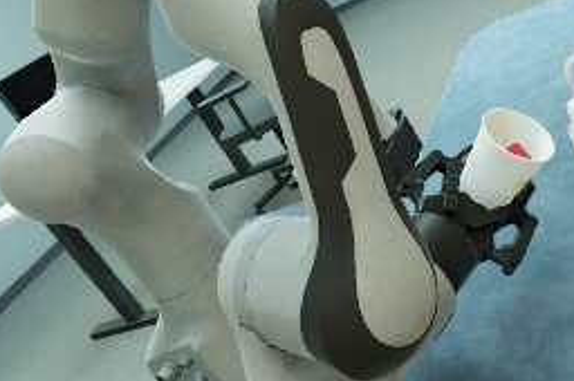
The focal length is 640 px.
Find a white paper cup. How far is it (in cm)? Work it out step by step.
Position in the image: (494, 180)
Opposite edges: (479, 203), (528, 117)
Span in the image = √((528 - 479)² + (203 - 117)²) = 99 px
True span ≈ 9.9 cm
Depth = focal length · true span / span in the image = 640 · 9.9 / 99 = 64.0 cm
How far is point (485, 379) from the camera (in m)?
0.582
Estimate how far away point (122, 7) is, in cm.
61.1
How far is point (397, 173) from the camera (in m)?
1.147
